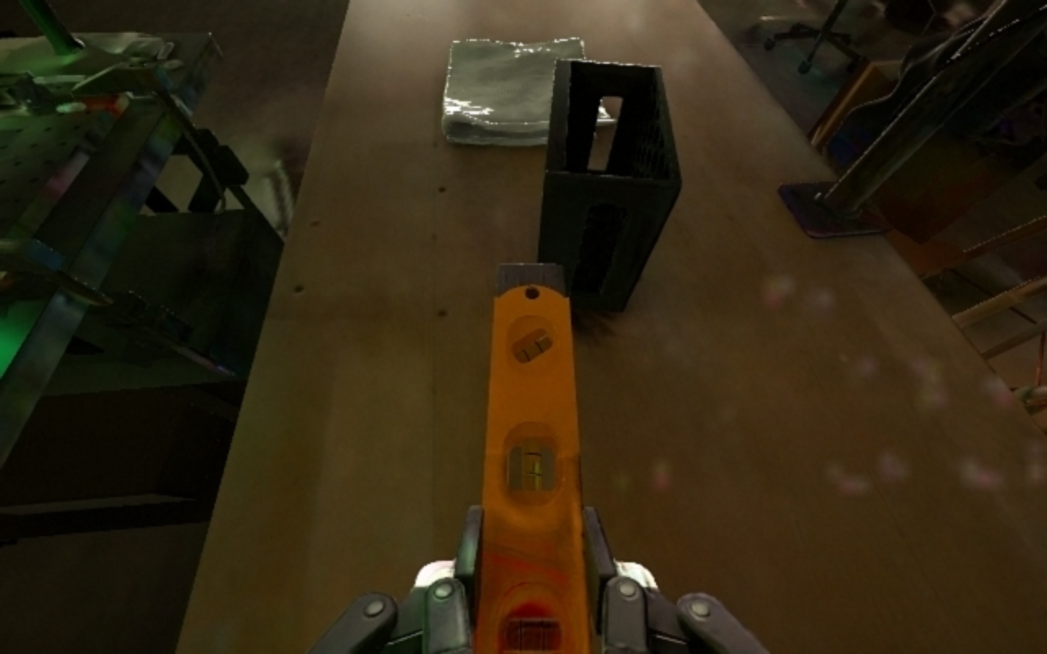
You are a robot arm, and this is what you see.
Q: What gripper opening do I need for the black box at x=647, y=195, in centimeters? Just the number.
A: 7.7
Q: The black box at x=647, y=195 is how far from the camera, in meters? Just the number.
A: 0.213
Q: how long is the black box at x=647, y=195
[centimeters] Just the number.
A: 18.5
